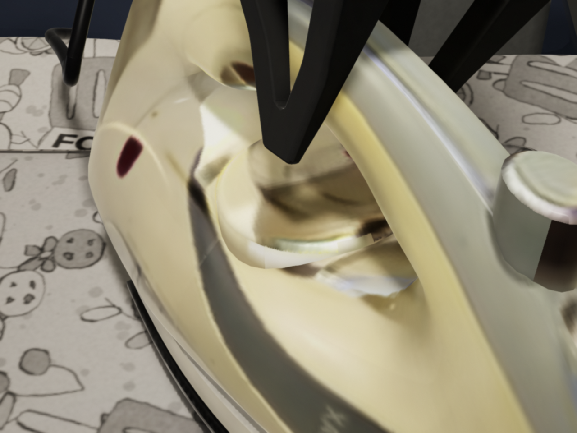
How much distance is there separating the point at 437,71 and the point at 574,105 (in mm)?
234

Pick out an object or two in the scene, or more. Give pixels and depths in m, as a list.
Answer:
- black iron power cord [69, 77]: 0.355 m

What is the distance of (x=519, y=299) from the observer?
0.705 ft

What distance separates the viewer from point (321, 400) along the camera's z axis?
0.894 ft

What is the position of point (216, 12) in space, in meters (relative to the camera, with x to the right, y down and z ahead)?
(-0.023, -0.064, 0.293)

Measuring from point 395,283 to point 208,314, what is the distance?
69 mm

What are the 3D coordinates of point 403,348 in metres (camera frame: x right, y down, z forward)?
(0.031, 0.036, 0.255)

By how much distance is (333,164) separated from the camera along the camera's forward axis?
0.309 meters

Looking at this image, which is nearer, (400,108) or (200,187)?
(400,108)

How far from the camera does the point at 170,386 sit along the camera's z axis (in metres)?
0.351

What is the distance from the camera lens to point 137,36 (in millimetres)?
334

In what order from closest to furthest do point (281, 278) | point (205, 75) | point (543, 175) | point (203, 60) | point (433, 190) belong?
point (543, 175), point (433, 190), point (281, 278), point (203, 60), point (205, 75)

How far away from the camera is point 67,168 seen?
0.454 meters

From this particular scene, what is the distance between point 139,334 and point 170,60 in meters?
0.111

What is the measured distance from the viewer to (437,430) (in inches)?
9.76

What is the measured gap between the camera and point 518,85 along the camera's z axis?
0.491 m

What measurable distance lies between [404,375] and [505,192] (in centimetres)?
6.9

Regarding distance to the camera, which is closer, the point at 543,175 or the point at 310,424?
the point at 543,175
